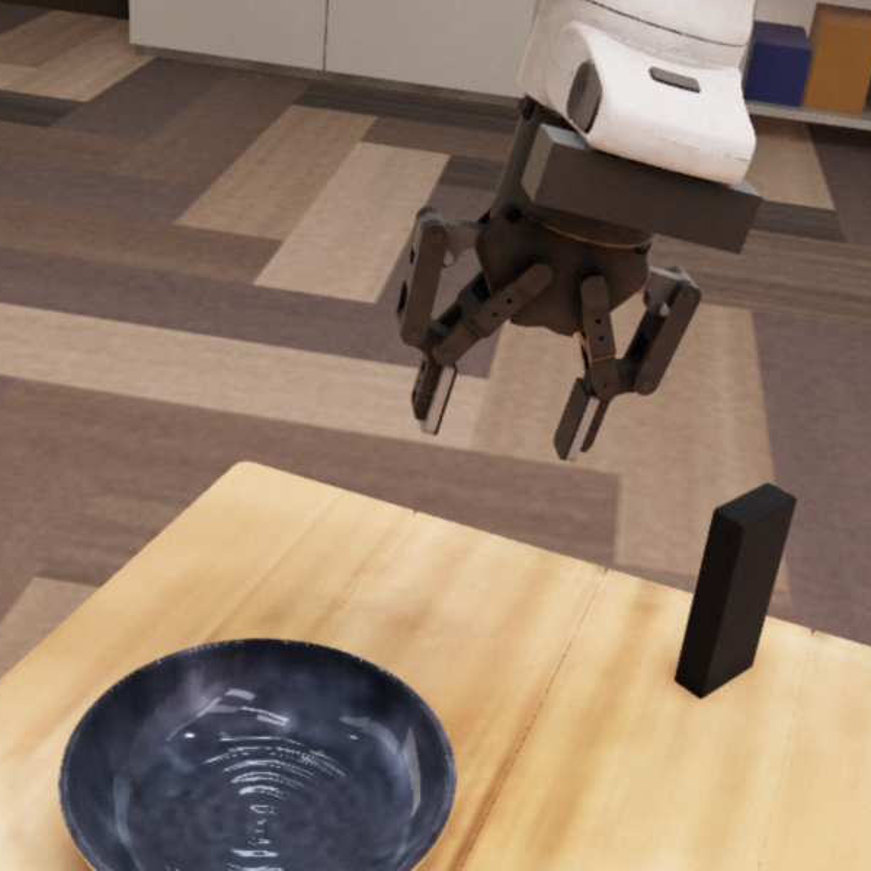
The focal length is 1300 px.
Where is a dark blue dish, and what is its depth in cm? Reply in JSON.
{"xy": [277, 820], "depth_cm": 69.5}
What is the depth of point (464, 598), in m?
0.899
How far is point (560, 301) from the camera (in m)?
0.598
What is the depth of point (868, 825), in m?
0.750
